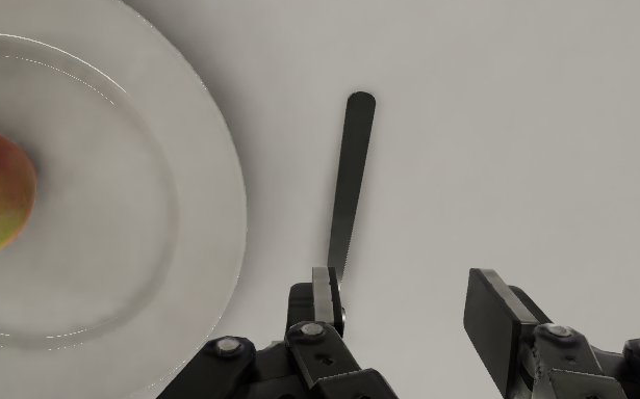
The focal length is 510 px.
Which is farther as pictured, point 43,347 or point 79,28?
point 43,347

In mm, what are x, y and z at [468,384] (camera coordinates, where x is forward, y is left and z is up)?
(349, -101, -126)

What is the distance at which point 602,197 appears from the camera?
313 mm

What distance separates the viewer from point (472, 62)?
0.284 m

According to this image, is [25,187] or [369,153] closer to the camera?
[25,187]

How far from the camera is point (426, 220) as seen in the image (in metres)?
0.311

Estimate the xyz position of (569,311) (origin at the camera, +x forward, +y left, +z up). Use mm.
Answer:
(336, -163, -73)

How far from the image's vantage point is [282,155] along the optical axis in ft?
0.964

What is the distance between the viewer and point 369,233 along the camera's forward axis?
0.311 meters

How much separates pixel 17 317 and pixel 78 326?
3.6 cm

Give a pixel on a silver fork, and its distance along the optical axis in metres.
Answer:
(339,239), 0.301 metres

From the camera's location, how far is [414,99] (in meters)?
0.288

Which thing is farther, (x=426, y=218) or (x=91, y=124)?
(x=426, y=218)

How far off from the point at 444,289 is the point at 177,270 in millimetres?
165

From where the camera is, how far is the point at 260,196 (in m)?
0.301

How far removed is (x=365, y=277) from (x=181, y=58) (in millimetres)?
168

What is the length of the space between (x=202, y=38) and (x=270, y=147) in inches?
2.68

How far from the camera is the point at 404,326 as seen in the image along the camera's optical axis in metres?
0.333
